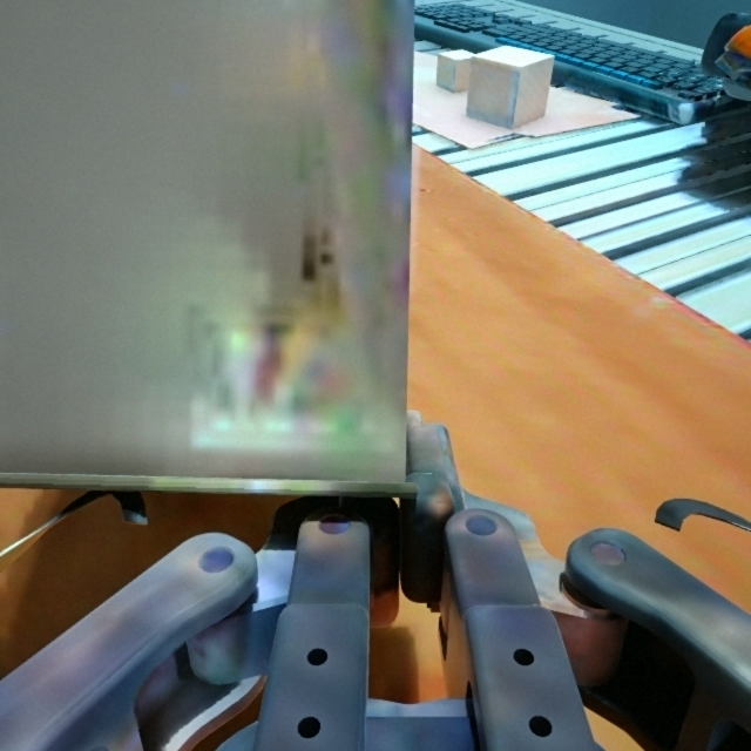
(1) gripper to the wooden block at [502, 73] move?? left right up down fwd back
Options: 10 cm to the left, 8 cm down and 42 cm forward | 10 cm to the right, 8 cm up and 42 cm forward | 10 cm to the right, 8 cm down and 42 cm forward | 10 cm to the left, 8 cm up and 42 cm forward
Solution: 10 cm to the right, 8 cm up and 42 cm forward
